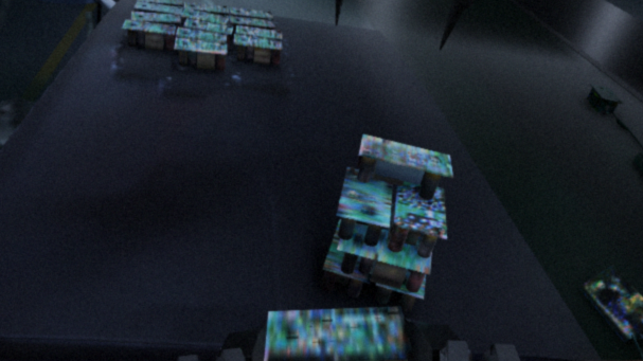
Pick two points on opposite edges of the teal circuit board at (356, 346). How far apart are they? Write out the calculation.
Physical span ~ 6.0 cm
Edge pixels: (265, 350), (409, 344)
Span in pixels = sqrt((409 - 265)**2 + (350 - 344)**2) = 144 px
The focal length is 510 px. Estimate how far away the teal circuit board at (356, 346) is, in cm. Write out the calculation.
Depth = focal length * physical span / span in pixels = 510 * 6.0 / 144 = 21.2 cm
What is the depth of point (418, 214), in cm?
32.7
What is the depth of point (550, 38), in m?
1.08
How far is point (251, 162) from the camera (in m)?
0.48
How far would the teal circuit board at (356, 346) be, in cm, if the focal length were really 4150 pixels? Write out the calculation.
Depth = focal length * physical span / span in pixels = 4150 * 6.0 / 144 = 172.9 cm
